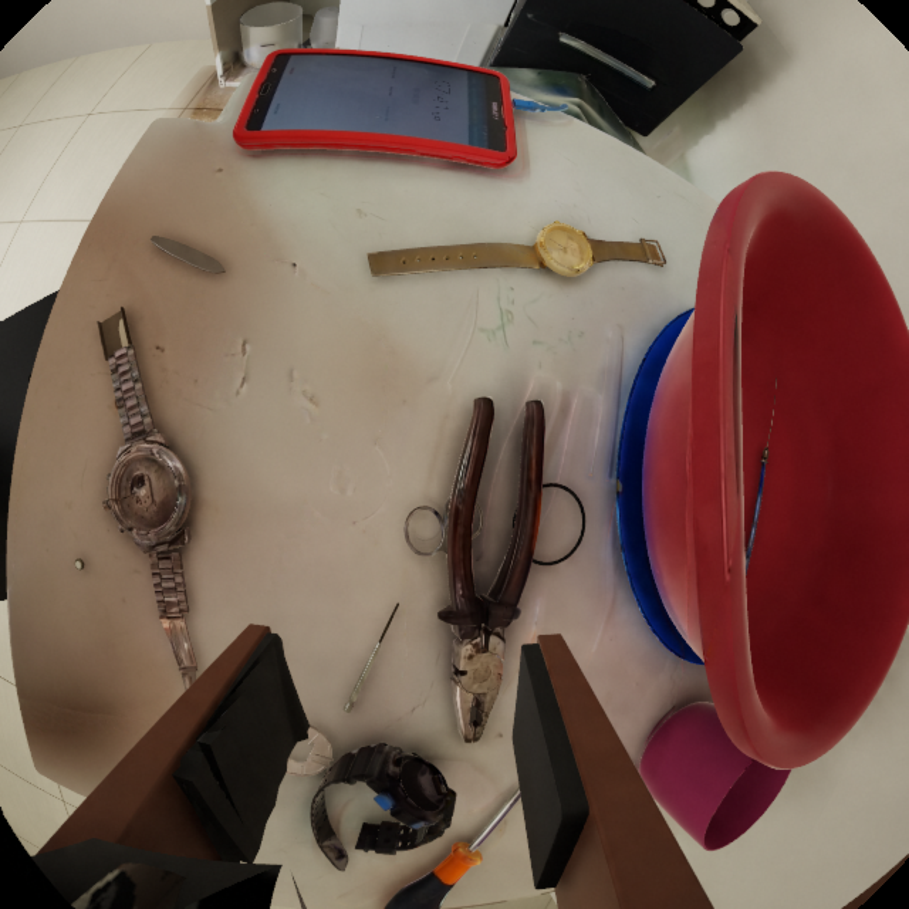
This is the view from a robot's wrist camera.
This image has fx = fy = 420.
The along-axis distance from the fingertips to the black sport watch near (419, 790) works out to 7.9cm.
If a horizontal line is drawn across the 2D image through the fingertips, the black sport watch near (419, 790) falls below it.
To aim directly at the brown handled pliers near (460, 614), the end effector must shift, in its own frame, down.
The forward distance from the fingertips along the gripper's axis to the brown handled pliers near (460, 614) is 11.8cm.
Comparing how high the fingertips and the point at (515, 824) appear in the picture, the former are higher.
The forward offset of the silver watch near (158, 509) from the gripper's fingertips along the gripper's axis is 10.5cm.
